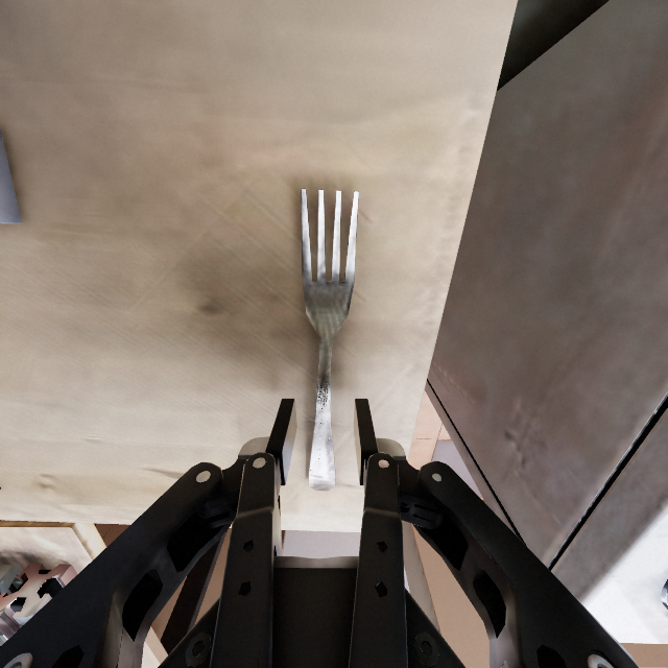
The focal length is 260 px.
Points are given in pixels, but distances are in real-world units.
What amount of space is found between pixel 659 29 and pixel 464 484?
0.40 metres

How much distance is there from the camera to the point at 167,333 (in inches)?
5.67

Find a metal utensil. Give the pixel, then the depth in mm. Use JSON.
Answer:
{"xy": [327, 317], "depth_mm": 135}

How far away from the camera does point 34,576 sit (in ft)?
0.77

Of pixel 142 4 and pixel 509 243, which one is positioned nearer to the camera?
pixel 142 4

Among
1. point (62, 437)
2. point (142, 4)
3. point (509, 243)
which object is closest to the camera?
point (142, 4)

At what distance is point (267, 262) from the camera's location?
129 mm

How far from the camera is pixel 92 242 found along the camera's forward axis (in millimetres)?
125

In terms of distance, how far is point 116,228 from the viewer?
0.401 ft

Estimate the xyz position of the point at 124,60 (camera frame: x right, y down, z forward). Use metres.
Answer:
(-0.080, -0.105, 0.098)

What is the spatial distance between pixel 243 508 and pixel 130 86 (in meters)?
0.16

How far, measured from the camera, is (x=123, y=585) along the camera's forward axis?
6.7cm

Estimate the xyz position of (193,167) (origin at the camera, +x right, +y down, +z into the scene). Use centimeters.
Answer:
(-6.1, -7.3, 11.2)

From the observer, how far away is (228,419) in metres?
0.17

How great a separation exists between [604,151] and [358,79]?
312 mm

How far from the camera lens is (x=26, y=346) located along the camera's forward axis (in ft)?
0.48

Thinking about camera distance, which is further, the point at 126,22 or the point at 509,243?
the point at 509,243

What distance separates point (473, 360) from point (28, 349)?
53.7 centimetres
